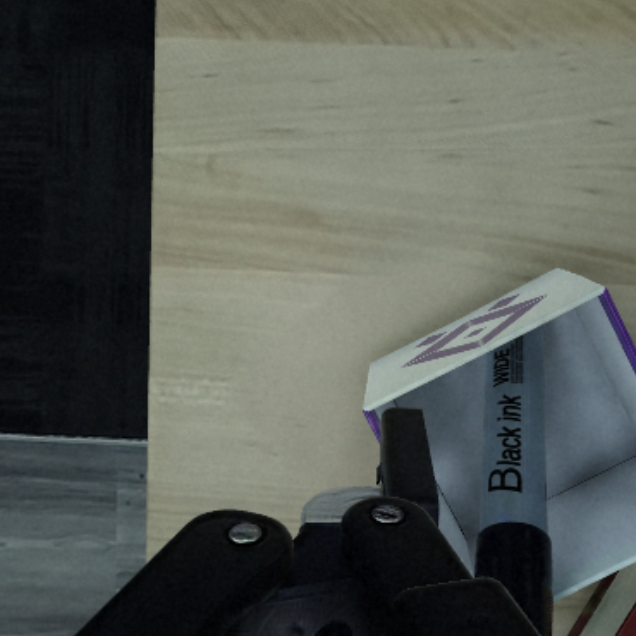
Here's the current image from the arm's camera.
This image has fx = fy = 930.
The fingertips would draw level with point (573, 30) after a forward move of 20.3 centimeters.
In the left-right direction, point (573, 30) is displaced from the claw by 4.2 centimeters to the right.
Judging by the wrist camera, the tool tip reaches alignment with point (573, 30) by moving up.
